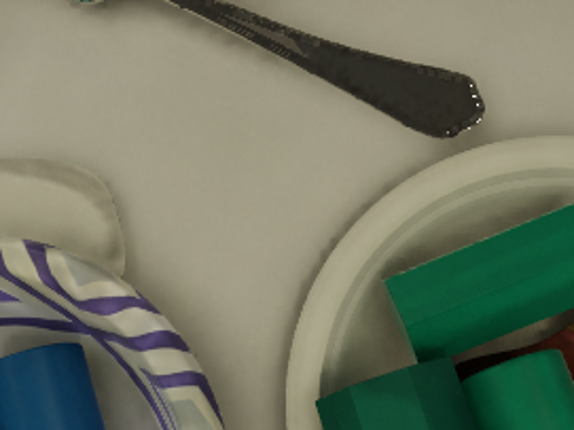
As the crow flies, the point at (375, 339) to the silver fork at pixel (386, 92) is 7.9cm.
As the crow flies, the point at (505, 24) to the point at (460, 172) is 5.9cm.
As the crow flies, the point at (274, 335) to the point at (422, 113) is 8.4cm.
As the crow flies, the point at (547, 312) to the point at (293, 424) is 7.8cm.
Seen from the camera, the point at (293, 424) lies at a depth of 24.4cm.
The silver fork at pixel (386, 92) has a depth from the camera of 28.2cm.
